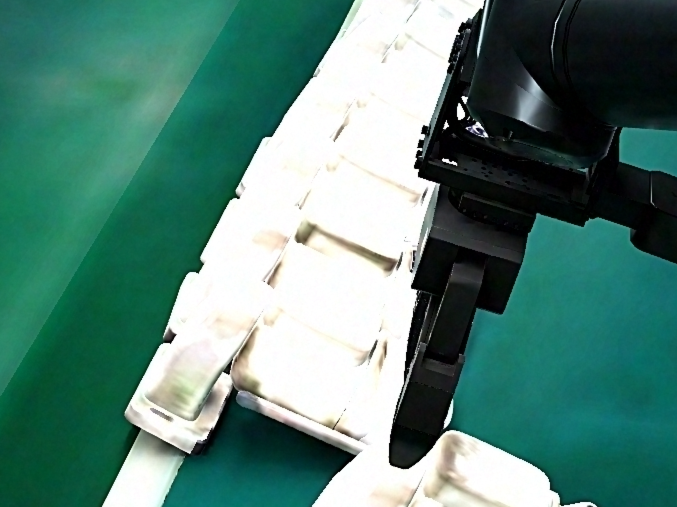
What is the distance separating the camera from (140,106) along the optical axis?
2.066 m

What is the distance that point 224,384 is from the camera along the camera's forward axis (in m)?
1.650

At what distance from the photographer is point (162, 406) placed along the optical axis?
5.253ft

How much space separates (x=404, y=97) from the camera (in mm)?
1812

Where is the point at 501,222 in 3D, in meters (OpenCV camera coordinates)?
(0.090, -0.017, 1.272)

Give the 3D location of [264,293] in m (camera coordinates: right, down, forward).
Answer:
(-0.050, 0.027, 1.563)

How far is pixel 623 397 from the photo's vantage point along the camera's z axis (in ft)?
5.388

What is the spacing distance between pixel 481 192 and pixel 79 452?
469 millimetres

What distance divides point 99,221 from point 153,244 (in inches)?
2.44

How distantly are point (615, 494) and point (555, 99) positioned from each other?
0.496m

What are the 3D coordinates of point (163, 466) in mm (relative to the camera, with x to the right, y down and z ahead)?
(-121, 148, 1594)

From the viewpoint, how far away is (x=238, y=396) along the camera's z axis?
156.0cm

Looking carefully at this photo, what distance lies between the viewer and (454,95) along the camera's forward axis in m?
1.258

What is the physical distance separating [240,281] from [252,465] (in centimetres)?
13.1

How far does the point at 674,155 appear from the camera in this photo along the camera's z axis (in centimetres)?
194.4

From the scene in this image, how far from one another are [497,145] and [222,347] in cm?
44.4

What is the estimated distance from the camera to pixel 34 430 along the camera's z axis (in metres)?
1.641

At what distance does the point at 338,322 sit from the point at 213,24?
71.7 centimetres
